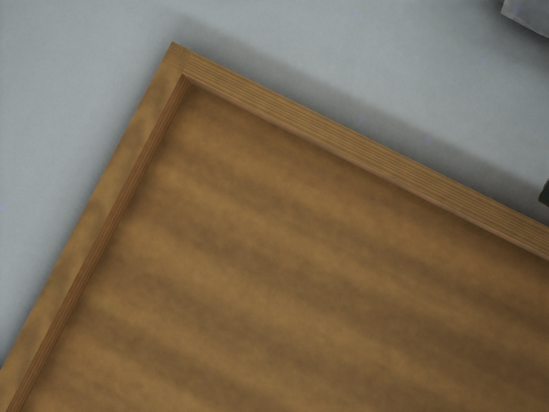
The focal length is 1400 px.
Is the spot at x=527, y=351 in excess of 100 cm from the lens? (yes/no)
no

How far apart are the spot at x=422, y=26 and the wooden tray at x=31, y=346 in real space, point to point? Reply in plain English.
The estimated distance from the wooden tray at x=31, y=346 to the spot at x=422, y=26 is 16.8 cm.

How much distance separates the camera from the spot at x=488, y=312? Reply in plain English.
The estimated depth of the spot at x=488, y=312 from the camera is 45.4 cm.

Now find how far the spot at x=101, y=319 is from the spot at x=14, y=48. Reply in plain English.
The vector from the spot at x=14, y=48 to the spot at x=101, y=319 has a length of 10.2 cm.

